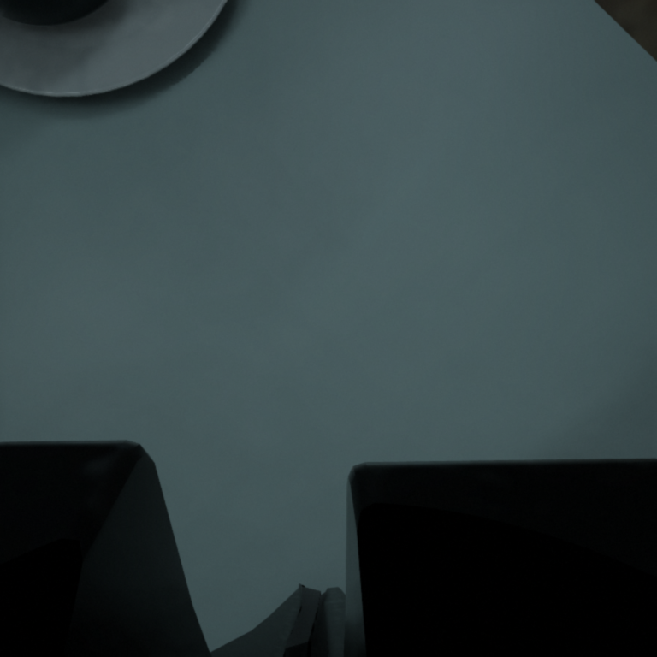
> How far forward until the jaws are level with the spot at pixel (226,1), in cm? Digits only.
16.7
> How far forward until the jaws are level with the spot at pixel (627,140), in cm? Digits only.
14.7
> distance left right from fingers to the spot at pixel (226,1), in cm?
left: 3.7
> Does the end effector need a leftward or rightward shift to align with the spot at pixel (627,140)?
right
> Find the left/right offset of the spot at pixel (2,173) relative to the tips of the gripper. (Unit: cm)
left: 12.5
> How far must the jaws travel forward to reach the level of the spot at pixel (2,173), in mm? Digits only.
141
